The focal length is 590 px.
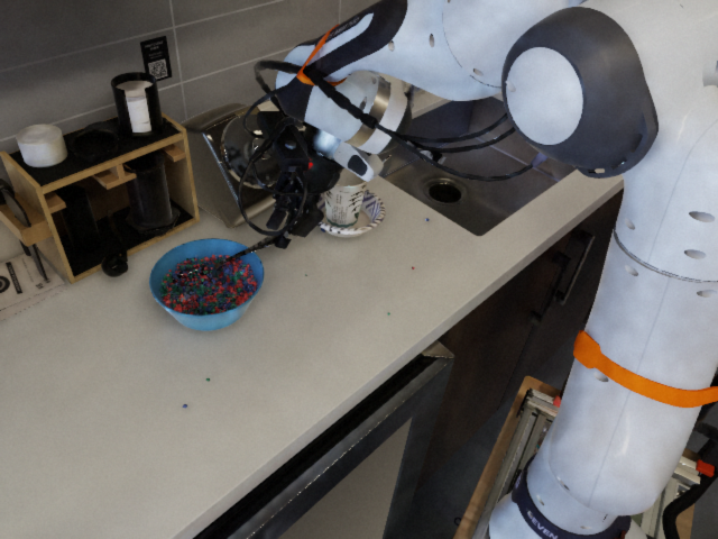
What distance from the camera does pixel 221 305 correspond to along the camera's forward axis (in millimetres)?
921

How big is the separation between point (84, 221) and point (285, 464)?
51.8 cm

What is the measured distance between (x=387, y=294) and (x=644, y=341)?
1.862ft

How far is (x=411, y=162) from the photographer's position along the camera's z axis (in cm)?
161.2

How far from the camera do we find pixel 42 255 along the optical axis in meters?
1.03

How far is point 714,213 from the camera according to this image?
409mm

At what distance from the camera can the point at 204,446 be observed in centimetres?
79.3

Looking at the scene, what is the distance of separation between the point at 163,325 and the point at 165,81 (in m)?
0.45

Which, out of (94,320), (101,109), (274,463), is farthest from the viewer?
(101,109)

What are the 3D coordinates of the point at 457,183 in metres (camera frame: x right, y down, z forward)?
(0.261, -0.229, 1.583)

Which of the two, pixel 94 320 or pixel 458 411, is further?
pixel 458 411

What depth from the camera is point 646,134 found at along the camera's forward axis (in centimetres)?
39.6

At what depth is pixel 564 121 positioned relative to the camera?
0.41 metres

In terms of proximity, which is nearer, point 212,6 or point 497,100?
point 212,6

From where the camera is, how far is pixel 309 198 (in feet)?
2.99

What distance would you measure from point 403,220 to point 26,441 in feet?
2.40

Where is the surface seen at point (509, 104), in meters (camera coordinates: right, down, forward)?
(0.112, -0.123, 0.443)
